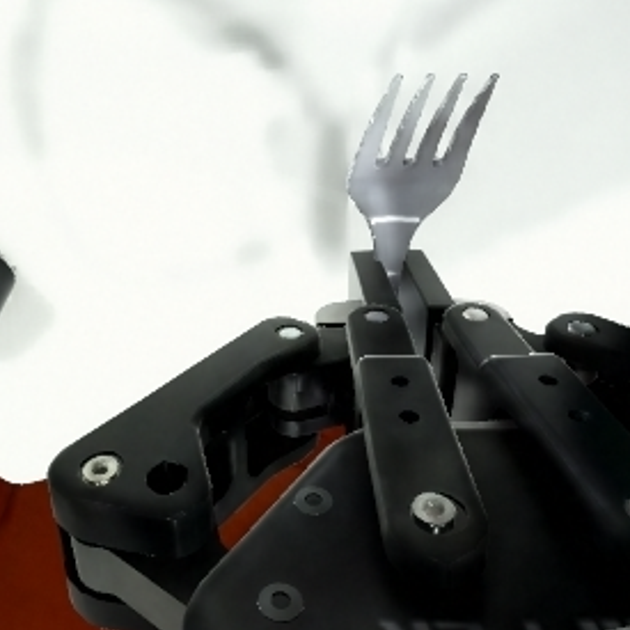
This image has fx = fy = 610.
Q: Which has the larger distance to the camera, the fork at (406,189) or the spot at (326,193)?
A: spot at (326,193)
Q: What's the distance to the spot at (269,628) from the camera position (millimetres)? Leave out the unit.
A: 69
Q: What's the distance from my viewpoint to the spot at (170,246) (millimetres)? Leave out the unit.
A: 253
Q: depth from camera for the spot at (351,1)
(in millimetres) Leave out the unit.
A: 188
